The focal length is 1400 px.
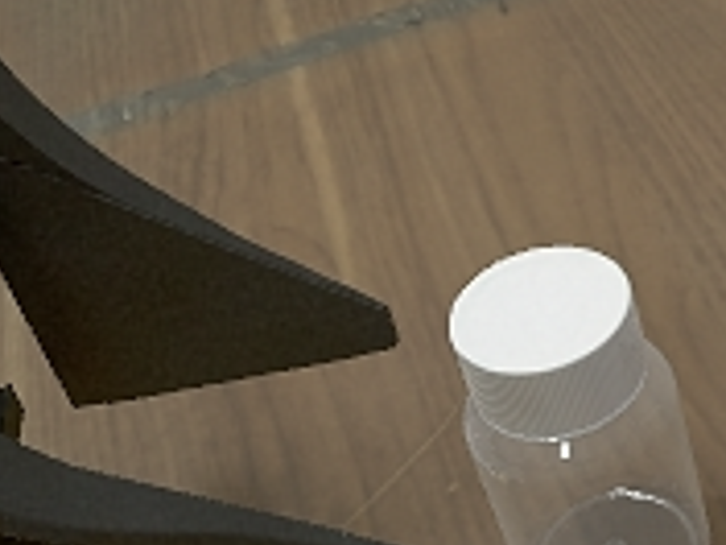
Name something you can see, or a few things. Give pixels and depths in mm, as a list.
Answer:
- clear medicine bottle (633, 534): 283 mm

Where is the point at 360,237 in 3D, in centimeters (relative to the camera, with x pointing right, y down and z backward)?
(0.0, -1.1, -44.8)

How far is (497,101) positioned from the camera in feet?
1.592

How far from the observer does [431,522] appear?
34.8 centimetres

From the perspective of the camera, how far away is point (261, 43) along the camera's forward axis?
0.567 metres

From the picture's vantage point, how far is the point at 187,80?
56.0cm

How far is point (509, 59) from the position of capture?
0.504m

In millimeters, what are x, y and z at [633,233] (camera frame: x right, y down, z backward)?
(80, -12, -409)

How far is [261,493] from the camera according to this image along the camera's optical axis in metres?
0.375

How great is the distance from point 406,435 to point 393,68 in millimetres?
190

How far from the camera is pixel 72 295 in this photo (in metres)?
0.322

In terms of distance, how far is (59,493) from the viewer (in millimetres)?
237
